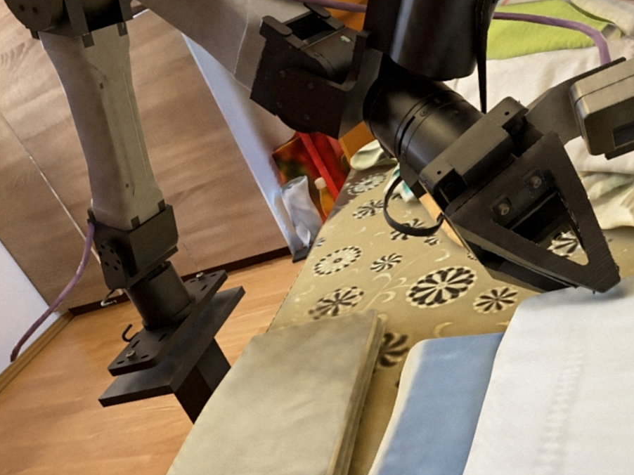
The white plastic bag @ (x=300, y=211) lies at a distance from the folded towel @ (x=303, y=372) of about 1.57 m.
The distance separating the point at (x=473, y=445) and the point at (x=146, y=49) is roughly 1.84 m.
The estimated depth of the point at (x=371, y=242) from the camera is 0.73 m.
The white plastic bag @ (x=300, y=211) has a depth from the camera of 2.01 m.
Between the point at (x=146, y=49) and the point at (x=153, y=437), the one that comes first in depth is the point at (x=153, y=437).
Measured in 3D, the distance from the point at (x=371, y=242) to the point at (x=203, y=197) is 1.39 m.
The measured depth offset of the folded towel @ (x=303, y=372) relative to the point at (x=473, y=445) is 0.25 m.
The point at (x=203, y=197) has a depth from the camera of 2.04 m.
